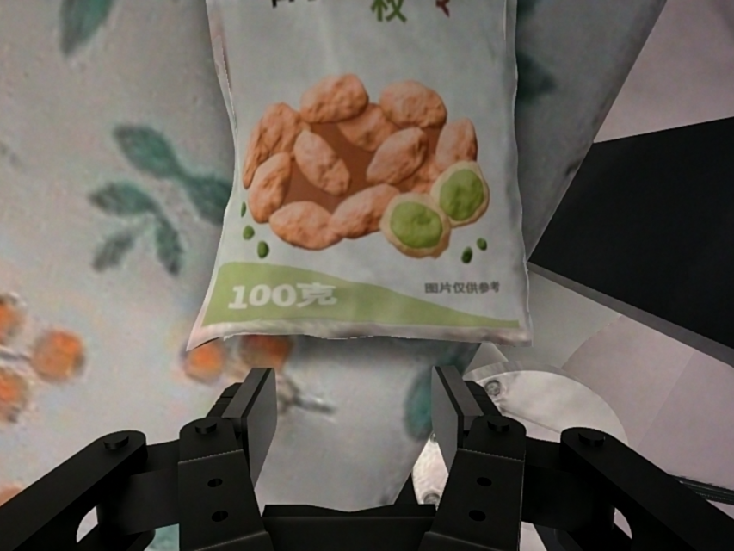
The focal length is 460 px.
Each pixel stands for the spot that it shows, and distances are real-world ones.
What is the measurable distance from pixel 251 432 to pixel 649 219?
33.5cm

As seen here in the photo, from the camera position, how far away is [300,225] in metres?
0.125

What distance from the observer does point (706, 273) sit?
272 millimetres

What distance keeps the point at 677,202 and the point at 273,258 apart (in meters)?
0.311

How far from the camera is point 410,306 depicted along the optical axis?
13.2cm

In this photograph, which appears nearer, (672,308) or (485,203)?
(485,203)

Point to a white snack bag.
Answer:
(390, 161)

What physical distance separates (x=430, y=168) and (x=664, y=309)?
0.761 feet

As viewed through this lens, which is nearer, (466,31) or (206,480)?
(206,480)

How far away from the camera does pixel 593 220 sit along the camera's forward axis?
0.418m

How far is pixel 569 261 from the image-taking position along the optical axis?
0.421 metres

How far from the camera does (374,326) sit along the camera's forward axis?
13.4 centimetres

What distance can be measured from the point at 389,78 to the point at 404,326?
2.64 inches

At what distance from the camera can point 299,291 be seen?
13.1 centimetres

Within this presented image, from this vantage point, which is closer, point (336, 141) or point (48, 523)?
point (48, 523)

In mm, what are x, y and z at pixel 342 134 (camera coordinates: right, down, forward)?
(-6, -36, 117)

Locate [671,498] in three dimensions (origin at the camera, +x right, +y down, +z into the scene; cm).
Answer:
(5.3, 3.9, 8.4)

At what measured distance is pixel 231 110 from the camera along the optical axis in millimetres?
144
